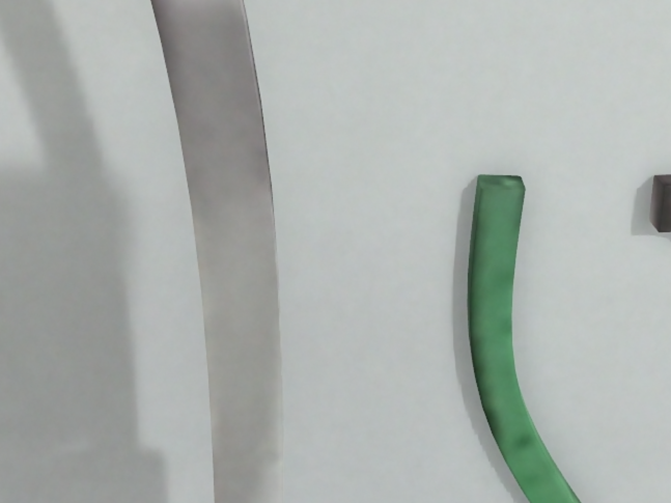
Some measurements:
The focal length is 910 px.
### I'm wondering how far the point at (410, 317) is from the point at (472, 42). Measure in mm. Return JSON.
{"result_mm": 41}

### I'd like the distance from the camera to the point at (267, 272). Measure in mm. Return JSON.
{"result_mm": 69}

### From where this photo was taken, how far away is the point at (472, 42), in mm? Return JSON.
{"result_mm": 121}

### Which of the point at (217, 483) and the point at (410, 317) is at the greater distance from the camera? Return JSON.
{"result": "point at (410, 317)"}

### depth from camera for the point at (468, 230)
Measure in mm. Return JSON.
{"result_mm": 132}

